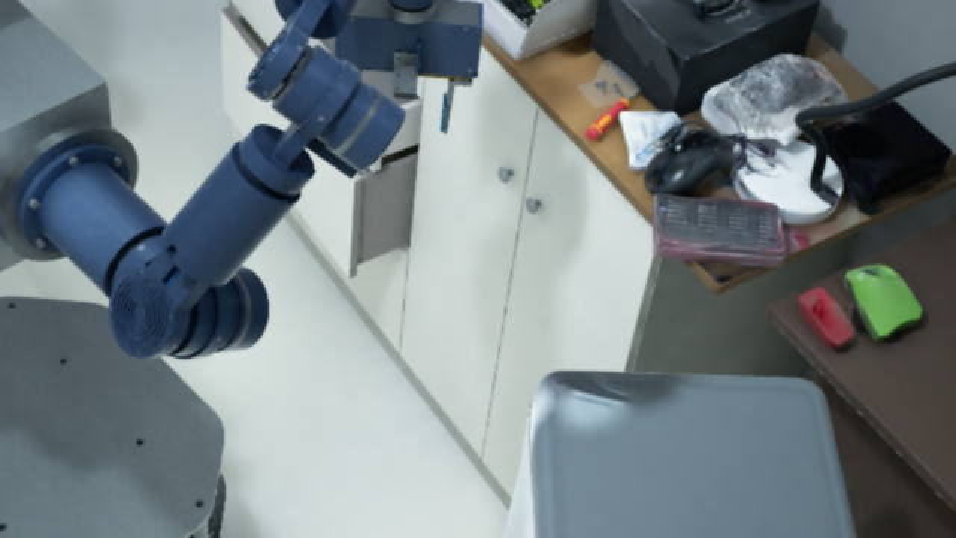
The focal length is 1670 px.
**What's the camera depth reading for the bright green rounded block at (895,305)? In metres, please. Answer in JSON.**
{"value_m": 2.06}

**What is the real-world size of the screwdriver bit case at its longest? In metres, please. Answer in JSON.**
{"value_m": 0.16}

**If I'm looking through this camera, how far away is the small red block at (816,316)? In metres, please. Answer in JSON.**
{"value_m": 2.04}

